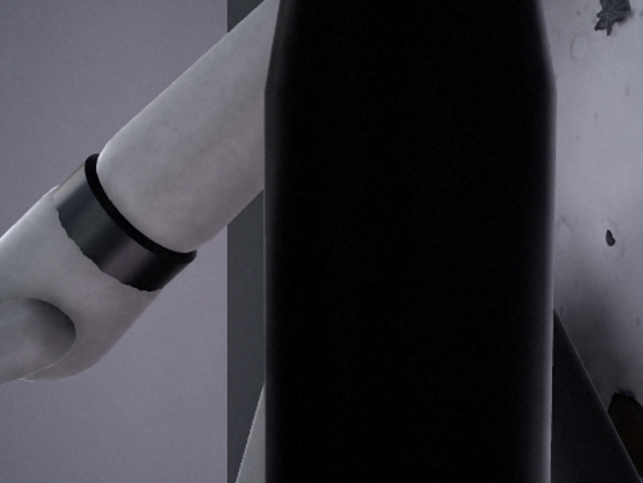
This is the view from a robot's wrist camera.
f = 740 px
Is it more than 170 millimeters from the camera to point (x=356, y=191)? (Y/N) N
Using depth, how far is point (x=353, y=155) from point (x=173, y=97)? Around 241 millimeters, point to point.
What distance separates point (x=229, y=123) from point (x=570, y=442)? Roughly 225 millimeters in a straight line.
point (x=570, y=442) or point (x=173, y=97) nearer to camera Point (x=173, y=97) is closer.
Give me the depth of point (x=547, y=307). It's about 82 millimeters away.
how about point (x=353, y=155), is it farther than 30 millimeters from the camera
(Y/N) Y
